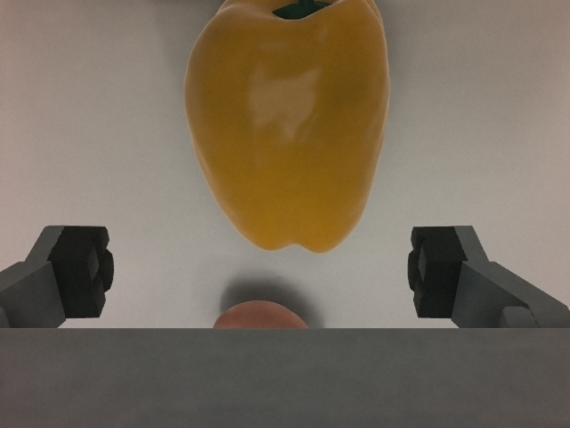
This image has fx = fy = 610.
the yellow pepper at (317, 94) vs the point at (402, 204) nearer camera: yellow pepper at (317, 94)
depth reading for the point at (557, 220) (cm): 30
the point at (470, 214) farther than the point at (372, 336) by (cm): 19
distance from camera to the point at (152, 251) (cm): 32
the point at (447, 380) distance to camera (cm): 10
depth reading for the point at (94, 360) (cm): 10
